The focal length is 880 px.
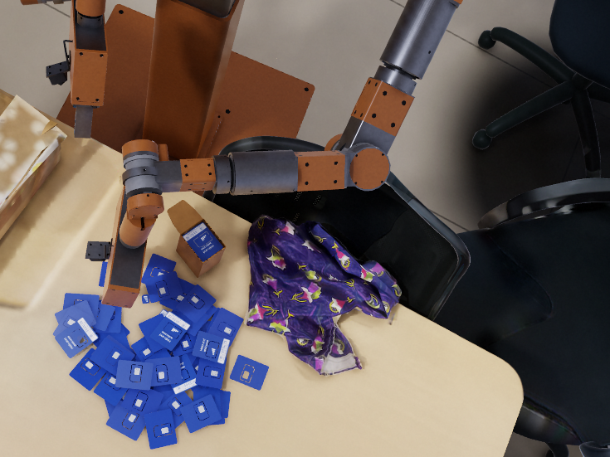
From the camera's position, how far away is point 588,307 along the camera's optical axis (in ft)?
6.46

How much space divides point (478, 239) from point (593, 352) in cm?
35.0

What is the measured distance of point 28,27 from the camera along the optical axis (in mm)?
2481

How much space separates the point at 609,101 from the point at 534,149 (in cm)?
26.4

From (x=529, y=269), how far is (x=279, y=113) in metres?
0.75

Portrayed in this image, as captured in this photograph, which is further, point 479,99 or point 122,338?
point 479,99

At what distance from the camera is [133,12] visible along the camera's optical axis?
2.28 meters

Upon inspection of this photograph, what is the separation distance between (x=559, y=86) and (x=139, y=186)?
6.019 feet

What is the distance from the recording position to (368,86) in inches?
49.04

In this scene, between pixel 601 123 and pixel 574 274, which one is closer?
pixel 574 274

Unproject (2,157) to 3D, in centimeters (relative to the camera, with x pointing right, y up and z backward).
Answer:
(-47.1, 11.1, -136.5)

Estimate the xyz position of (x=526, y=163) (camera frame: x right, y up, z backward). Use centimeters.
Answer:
(67.7, 19.8, -268.9)

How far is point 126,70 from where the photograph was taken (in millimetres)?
2215

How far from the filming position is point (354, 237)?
61.84 inches

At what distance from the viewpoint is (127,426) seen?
1.38 metres

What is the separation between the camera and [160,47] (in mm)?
1723

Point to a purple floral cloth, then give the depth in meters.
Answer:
(292,307), 1.482 meters

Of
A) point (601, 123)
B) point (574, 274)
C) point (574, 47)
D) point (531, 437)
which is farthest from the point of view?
point (601, 123)
